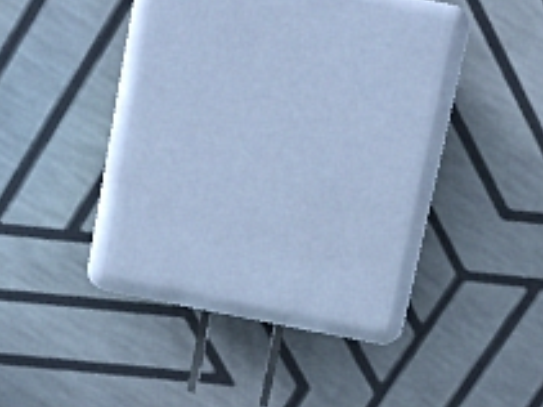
pixel <461, 32> → the white charger at <292, 112> length (m) = 0.03
lens-to-white charger at <292, 112> distance (m) = 0.10
pixel <173, 119> depth (m) = 0.10
camera-to-pixel <37, 243> distance (m) = 0.13
measured distance pixel <536, 400> to pixel <528, 94> (m) = 0.06
pixel <415, 99> distance from viewpoint (m) = 0.10
